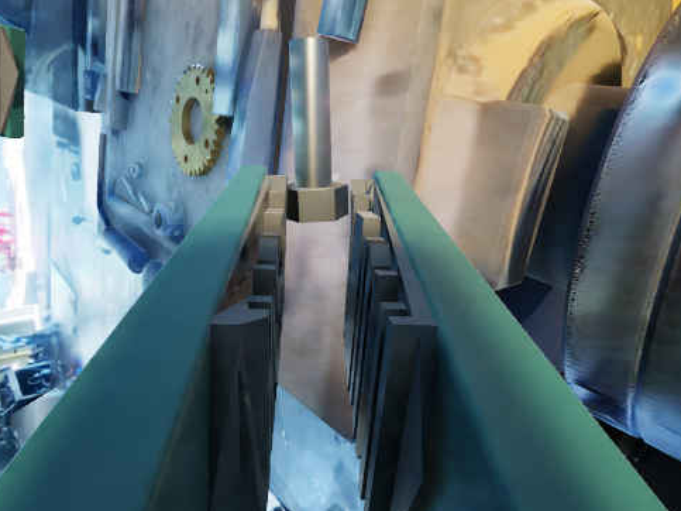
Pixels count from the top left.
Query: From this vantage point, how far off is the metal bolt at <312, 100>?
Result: About 7.1cm.
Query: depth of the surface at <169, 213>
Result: 36.2cm, roughly.
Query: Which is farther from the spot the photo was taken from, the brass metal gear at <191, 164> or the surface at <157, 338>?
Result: The brass metal gear at <191, 164> is further away.
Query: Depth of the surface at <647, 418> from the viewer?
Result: It's roughly 20.4cm from the lens.
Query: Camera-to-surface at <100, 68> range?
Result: The surface at <100, 68> sits about 46.5cm away.
